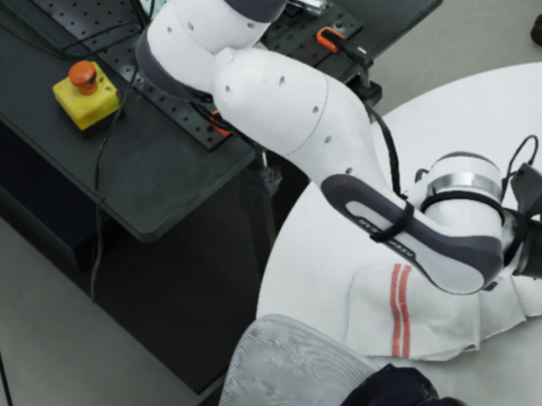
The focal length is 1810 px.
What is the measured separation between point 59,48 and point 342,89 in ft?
2.183

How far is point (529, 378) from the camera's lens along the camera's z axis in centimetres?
242.4

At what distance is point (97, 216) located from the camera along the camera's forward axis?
8.302ft

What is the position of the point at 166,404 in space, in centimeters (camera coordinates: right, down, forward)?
(-19.1, 36.6, 328.5)

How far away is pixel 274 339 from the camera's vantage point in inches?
85.18

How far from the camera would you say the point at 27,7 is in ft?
8.945

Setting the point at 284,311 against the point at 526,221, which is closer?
the point at 526,221

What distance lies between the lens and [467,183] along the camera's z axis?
2.218 m

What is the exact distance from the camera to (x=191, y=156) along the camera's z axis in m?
2.550

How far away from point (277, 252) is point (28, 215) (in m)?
0.884

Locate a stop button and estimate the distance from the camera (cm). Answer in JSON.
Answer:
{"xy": [92, 102], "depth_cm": 255.1}

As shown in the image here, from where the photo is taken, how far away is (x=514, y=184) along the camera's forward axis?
2.383m

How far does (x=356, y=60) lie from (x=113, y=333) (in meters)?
1.001

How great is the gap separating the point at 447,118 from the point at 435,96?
44 mm

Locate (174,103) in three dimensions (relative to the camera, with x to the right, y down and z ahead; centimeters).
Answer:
(-13.8, -14.2, 259.1)

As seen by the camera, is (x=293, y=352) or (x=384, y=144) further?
(x=384, y=144)

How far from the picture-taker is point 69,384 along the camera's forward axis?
3.325m
